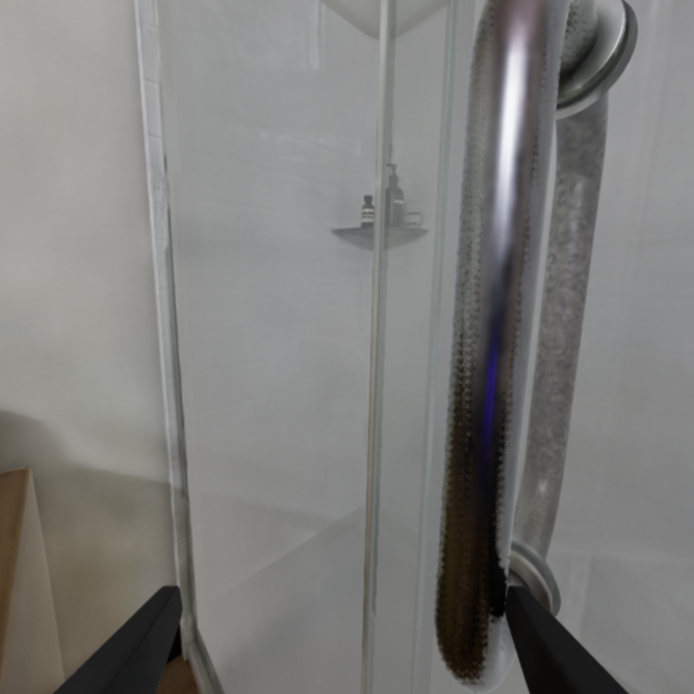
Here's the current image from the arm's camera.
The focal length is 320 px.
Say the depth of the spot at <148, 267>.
75.9 centimetres.

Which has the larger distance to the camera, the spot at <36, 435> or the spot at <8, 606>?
The spot at <36, 435>.

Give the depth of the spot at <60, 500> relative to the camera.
74.3 centimetres.

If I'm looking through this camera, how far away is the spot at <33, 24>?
56.2 centimetres.

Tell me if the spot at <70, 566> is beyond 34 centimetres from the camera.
Yep.

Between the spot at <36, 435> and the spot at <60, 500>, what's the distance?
16.3 centimetres.

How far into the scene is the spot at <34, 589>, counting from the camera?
52.6 centimetres.

